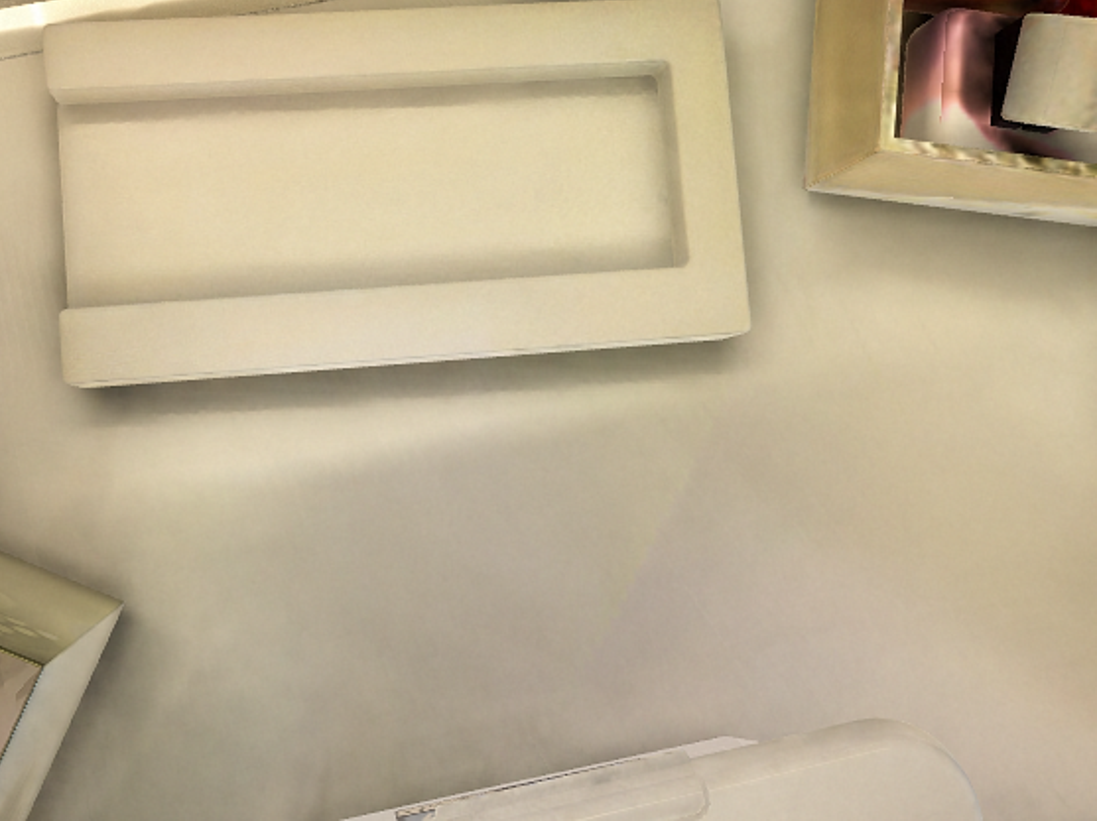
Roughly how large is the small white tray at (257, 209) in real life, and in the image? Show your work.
True span ≈ 22.0 cm
Edges: (63, 206), (736, 164)
Span in the image = √((736 − 63)² + (206 − 164)²) = 674 px
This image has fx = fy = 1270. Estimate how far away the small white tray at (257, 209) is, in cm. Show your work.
Depth = focal length × true span ÷ span in the image = 1270 × 22.0 ÷ 674 = 41.5 cm
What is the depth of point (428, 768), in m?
0.422
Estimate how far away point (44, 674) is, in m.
0.290
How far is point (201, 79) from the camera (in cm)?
40.3
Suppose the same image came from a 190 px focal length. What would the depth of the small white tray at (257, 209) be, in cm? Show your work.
Depth = focal length × true span ÷ span in the image = 190 × 22.0 ÷ 674 = 6.2 cm
